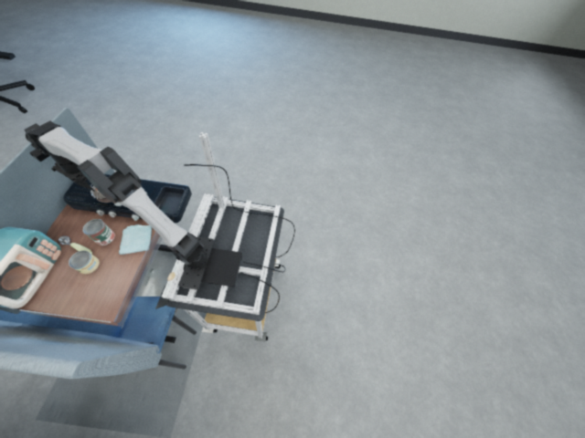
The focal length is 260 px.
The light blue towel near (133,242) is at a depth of 97 centimetres.
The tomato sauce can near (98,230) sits 92 centimetres from the camera.
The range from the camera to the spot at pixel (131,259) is 95 centimetres.
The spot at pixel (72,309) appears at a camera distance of 84 centimetres.
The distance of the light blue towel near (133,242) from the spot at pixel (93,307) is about 25 centimetres.
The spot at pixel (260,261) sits 102 centimetres from the camera.
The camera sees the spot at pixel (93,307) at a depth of 85 centimetres.
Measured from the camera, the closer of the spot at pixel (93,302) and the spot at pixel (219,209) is the spot at pixel (93,302).
